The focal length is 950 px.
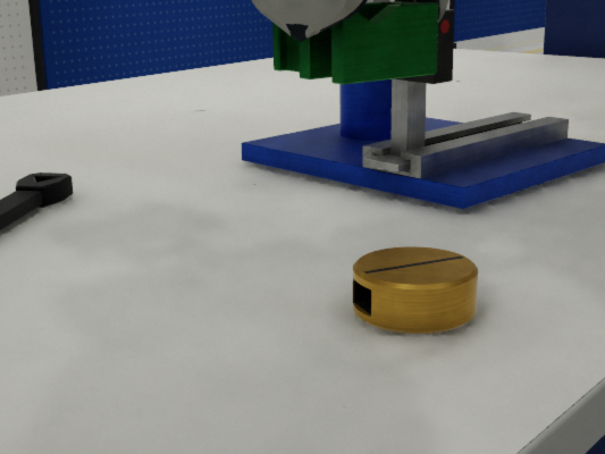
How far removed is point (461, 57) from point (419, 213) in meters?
0.62

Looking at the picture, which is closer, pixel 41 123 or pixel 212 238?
pixel 212 238

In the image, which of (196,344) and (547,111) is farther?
(547,111)

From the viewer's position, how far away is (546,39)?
3.532 feet

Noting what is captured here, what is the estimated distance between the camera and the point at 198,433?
235mm

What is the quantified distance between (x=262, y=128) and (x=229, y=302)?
1.040 feet

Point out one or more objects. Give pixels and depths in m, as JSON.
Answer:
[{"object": "rod", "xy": [22, 204], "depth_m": 0.418}, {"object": "pendulum bob", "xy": [430, 280], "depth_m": 0.289}]

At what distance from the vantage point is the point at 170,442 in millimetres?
231

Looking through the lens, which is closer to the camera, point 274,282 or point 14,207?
point 274,282

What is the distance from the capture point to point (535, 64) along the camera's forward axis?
941mm

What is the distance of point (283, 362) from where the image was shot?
0.27 metres

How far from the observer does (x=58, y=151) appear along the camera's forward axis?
563 mm

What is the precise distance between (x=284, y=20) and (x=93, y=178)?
0.22 m

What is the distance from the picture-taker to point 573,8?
104.4cm

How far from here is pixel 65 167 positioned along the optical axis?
0.52 metres

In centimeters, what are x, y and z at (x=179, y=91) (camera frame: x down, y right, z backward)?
(-11.3, -10.2, -79.1)

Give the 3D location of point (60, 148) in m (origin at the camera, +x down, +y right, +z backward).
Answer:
(-0.047, -0.145, -0.572)

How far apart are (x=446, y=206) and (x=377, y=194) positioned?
37 millimetres
